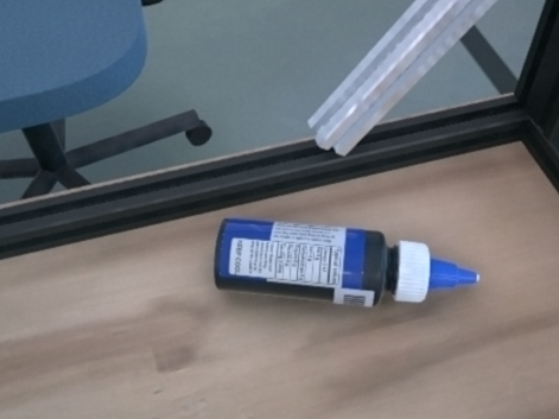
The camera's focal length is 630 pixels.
**Question:** Work out how far point 197,214 is from the camera's viewpoint.
(a) 96.1 centimetres
(b) 33.8 centimetres
(c) 57.0 centimetres
**Answer:** b

**Question:** Less than 16 centimetres between the lens and point 96,259?
(a) Yes
(b) No
**Answer:** b

**Question:** What's farther from the viewpoint: point 335,176 or the blue food coloring bottle at 291,272?
(a) point 335,176
(b) the blue food coloring bottle at 291,272
**Answer:** a

**Question:** Tell me the distance between the camera and point 48,77.
(a) 82.5 centimetres
(b) 134.6 centimetres
**Answer:** a

